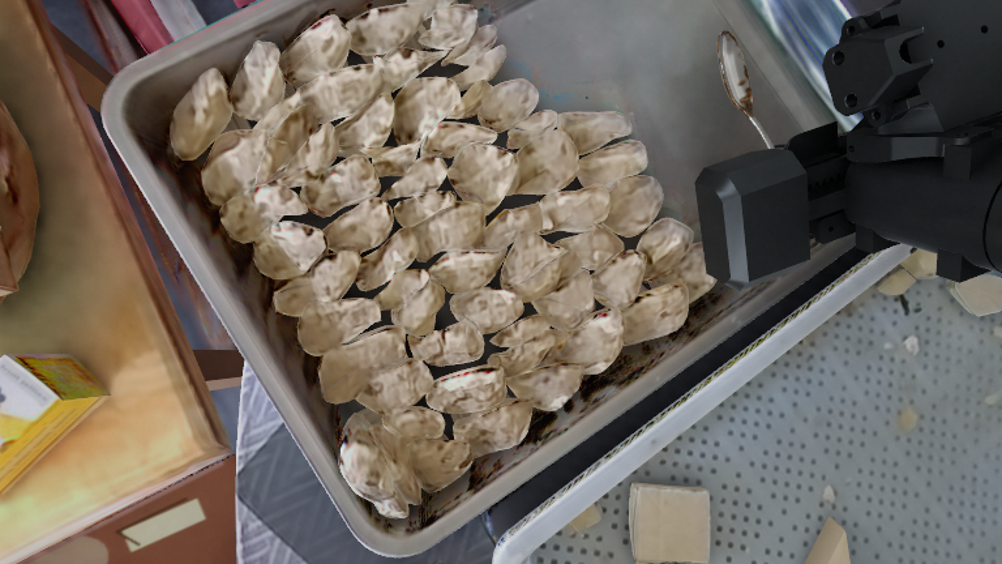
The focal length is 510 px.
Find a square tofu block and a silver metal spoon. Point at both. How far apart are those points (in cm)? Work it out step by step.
Square tofu block: at (666, 537), depth: about 33.7 cm
Silver metal spoon: at (733, 58), depth: about 34.6 cm
Offset in the image plane: about 32.5 cm
Depth offset = 34.6 - 33.7 = 0.9 cm
Distance = sqrt(offset in the image plane^2 + depth offset^2) = sqrt(32.5^2 + 0.9^2) = 32.5 cm
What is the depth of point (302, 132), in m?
0.338
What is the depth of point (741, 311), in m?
0.337
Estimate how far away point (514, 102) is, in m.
0.353
